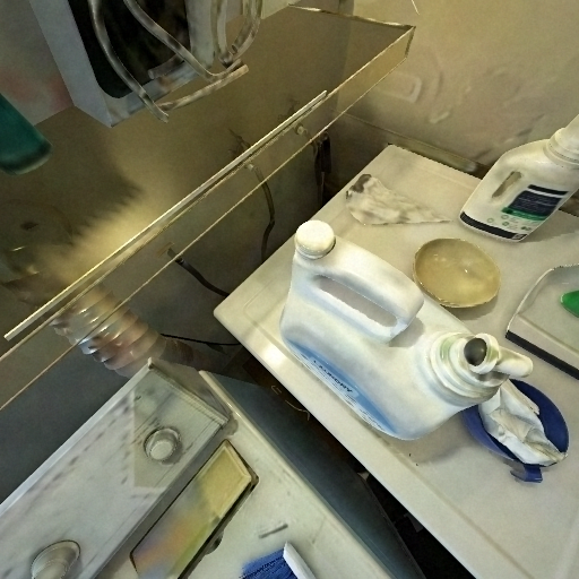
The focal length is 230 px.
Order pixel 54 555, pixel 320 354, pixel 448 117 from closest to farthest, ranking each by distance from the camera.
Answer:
pixel 320 354 → pixel 54 555 → pixel 448 117

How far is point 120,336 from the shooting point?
376 millimetres

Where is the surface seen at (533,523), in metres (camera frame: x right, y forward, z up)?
(0.322, 0.300, -0.309)

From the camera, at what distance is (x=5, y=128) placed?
23.6cm

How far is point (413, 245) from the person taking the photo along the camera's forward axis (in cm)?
50.1

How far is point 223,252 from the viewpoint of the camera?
80.2 cm

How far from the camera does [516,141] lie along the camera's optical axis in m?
0.559

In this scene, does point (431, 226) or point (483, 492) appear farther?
point (431, 226)

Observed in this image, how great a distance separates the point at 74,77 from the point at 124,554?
72.8 cm

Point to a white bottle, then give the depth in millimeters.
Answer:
(520,209), 421 millimeters

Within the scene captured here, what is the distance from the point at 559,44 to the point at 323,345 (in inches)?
28.68

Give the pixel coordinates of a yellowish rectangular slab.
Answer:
[167,539]

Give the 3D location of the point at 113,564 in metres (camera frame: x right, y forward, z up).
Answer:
(-0.294, 0.379, -0.461)

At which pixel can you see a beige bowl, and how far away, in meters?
[473, 278], 0.439 meters

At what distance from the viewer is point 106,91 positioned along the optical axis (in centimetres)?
27.5

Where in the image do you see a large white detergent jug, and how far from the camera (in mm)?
[378, 338], 226 mm

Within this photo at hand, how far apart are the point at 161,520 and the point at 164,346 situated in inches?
11.68

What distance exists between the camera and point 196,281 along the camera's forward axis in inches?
30.51

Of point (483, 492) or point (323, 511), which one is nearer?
point (483, 492)

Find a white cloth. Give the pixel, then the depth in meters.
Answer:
(370, 210), 0.548 meters

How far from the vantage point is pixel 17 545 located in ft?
0.973

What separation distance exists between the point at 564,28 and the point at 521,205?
33.2 cm
